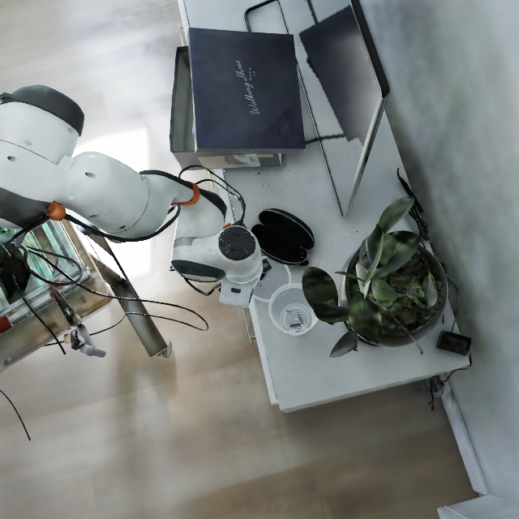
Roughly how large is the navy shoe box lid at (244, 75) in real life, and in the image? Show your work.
Physical span ≈ 31.8 cm
Opposite edges: (242, 31), (250, 153)
Span in the image = √((250 − 242)² + (153 − 31)²) = 122 px
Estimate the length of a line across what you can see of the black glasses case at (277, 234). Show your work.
Physical span ≈ 14.9 cm
Opposite edges: (257, 224), (309, 250)
Span in the image = √((309 − 257)² + (250 − 224)²) = 58 px
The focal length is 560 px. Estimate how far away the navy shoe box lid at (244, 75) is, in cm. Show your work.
Depth = focal length × physical span ÷ span in the image = 560 × 31.8 ÷ 122 = 146.0 cm
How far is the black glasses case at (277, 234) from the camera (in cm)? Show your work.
Depth = focal length × physical span ÷ span in the image = 560 × 14.9 ÷ 58 = 143.9 cm
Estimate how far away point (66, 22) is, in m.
2.420
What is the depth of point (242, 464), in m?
1.874
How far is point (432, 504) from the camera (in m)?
1.800
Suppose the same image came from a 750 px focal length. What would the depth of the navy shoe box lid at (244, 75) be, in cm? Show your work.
Depth = focal length × physical span ÷ span in the image = 750 × 31.8 ÷ 122 = 195.5 cm
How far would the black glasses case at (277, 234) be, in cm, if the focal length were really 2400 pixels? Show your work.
Depth = focal length × physical span ÷ span in the image = 2400 × 14.9 ÷ 58 = 616.6 cm
